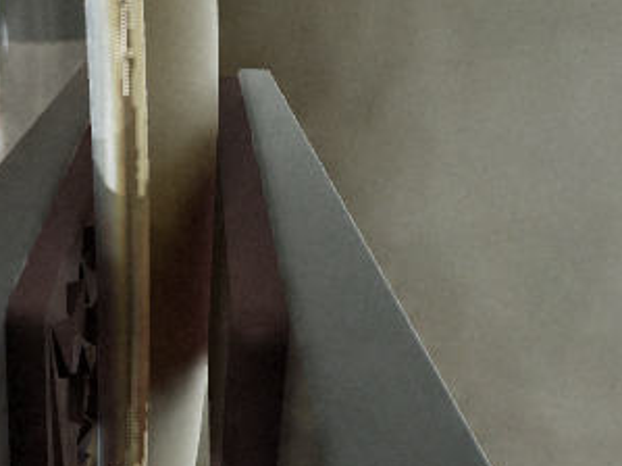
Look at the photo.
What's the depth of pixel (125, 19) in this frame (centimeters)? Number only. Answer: 4.2
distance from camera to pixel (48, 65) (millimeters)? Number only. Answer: 159
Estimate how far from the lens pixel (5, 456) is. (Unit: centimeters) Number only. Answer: 4.0
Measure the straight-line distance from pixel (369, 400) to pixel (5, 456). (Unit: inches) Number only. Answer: 0.8
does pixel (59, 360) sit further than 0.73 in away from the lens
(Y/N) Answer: Y
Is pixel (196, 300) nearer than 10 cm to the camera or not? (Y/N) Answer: Y
